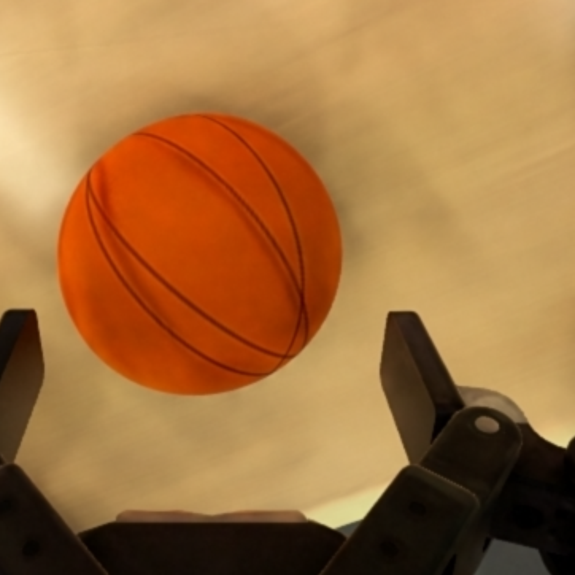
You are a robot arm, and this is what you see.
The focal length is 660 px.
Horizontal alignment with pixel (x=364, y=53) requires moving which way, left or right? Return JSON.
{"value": "right"}
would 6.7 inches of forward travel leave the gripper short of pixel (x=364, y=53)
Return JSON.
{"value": false}
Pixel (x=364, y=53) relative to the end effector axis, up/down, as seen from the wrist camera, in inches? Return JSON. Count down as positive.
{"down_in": -2.0}
